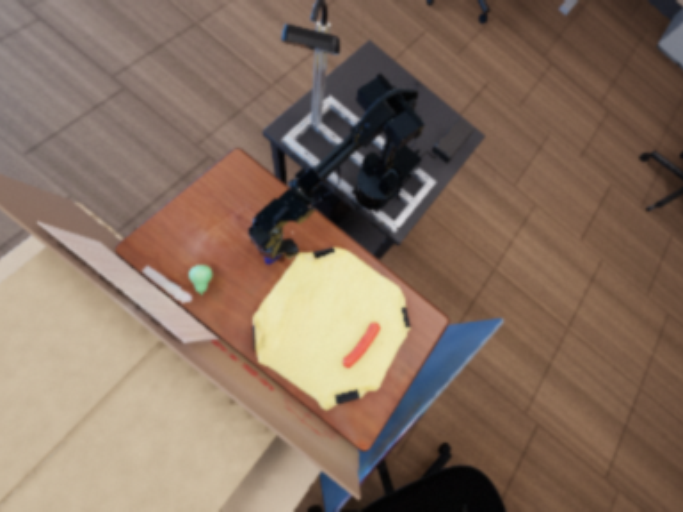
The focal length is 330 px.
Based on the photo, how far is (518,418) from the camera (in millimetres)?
1473

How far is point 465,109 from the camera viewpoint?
1.89 m

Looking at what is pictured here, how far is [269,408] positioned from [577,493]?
1.70 metres

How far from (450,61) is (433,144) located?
139.4 cm

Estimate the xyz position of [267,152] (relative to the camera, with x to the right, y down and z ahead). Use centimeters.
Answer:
(-34.4, -50.7, 167.3)

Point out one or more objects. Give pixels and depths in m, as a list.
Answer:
- yellow cloth (335,281): 0.749 m
- cardboard sheet (292,420): 0.589 m

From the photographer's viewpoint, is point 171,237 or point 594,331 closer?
point 171,237

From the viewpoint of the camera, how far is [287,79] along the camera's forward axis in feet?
5.88

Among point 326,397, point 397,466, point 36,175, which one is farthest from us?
point 36,175

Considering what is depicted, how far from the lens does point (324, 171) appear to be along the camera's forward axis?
1.717ft

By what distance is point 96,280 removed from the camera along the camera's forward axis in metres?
0.56

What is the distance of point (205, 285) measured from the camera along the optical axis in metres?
0.70

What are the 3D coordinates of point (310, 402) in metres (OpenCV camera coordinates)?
(-0.057, 0.297, 0.684)

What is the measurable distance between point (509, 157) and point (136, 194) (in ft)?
6.28

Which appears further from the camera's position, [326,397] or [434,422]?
[434,422]

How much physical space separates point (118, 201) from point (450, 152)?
139.5 centimetres

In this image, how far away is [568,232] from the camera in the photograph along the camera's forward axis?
5.784 feet

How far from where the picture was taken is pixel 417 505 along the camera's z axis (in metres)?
0.86
